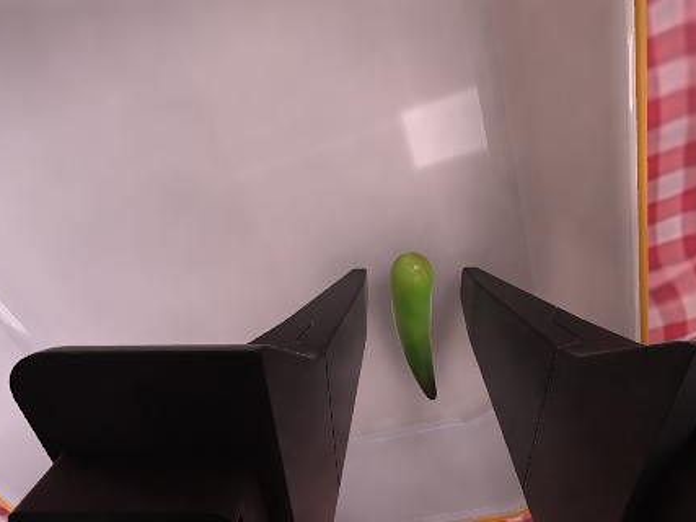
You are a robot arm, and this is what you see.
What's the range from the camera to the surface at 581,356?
5.1 centimeters
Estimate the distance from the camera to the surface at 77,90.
10.0 centimeters
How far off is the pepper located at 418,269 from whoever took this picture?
9.8 centimeters
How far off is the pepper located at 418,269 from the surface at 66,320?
12.4 centimeters
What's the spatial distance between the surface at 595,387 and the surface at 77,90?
13.3 centimeters
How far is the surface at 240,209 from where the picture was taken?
11.0 centimeters
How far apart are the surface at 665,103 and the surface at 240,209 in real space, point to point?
12.1 centimeters
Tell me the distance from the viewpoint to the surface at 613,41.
5.8 centimeters
